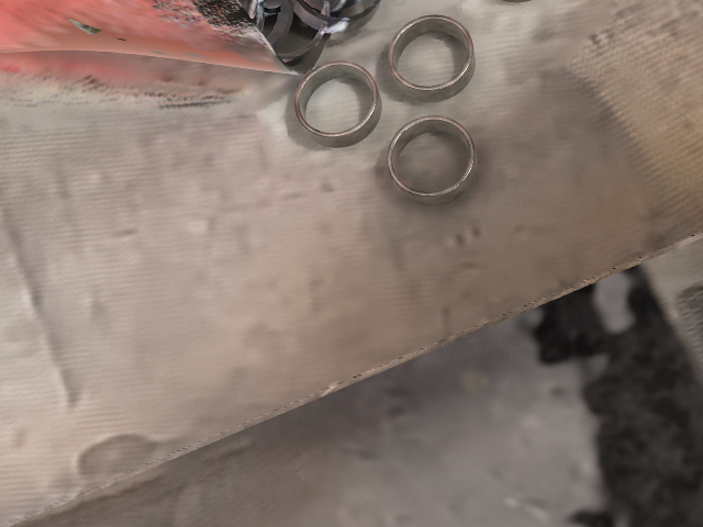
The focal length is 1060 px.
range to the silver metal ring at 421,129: 46.5 cm
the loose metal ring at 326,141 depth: 47.1 cm
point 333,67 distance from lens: 47.9 cm
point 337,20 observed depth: 47.3 cm
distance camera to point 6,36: 48.1 cm
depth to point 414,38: 48.6 cm
